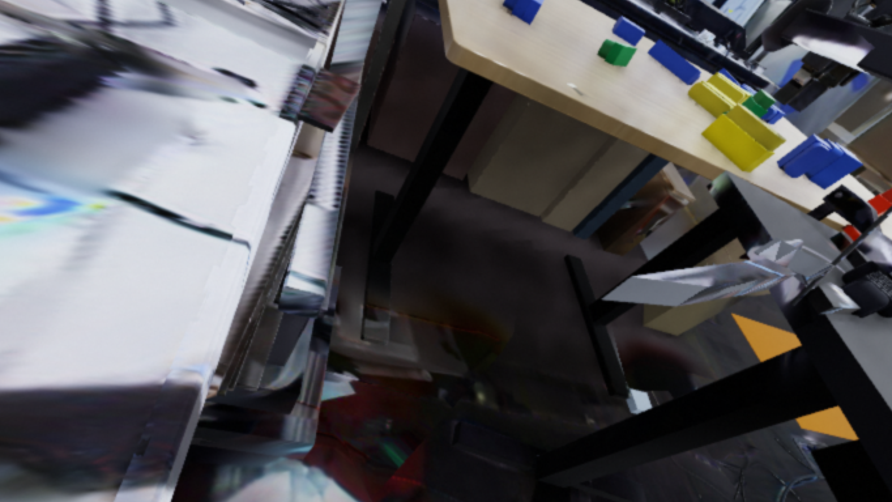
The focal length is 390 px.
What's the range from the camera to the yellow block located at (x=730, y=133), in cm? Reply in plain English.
The depth at the yellow block located at (x=730, y=133) is 63.5 centimetres.

